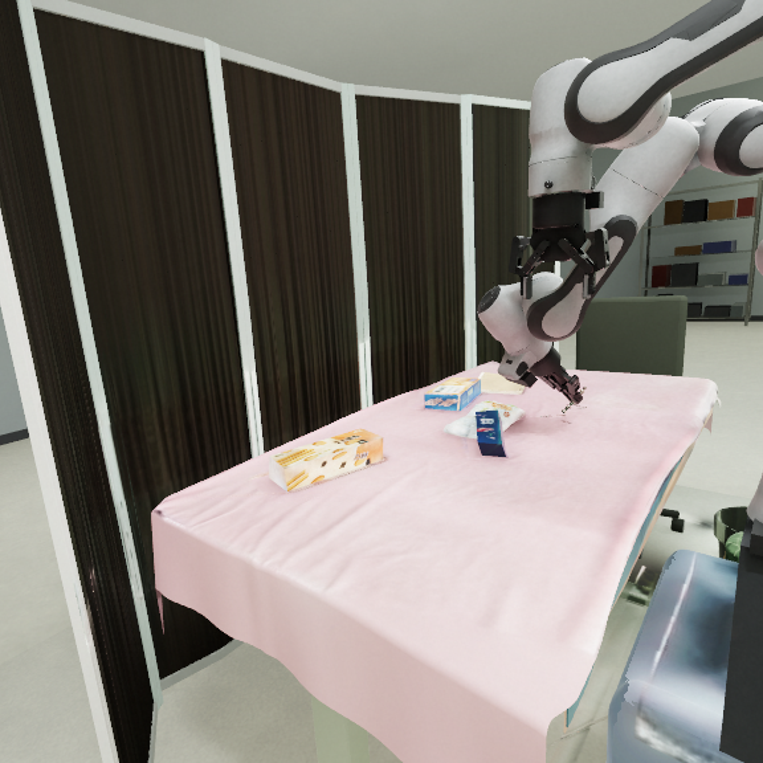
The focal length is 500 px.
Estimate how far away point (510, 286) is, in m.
1.057
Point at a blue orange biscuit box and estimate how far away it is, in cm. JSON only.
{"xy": [453, 392], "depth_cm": 135.3}
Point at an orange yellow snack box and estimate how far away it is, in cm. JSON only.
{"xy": [339, 456], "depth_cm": 98.3}
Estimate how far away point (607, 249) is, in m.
0.751
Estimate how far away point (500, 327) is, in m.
1.067
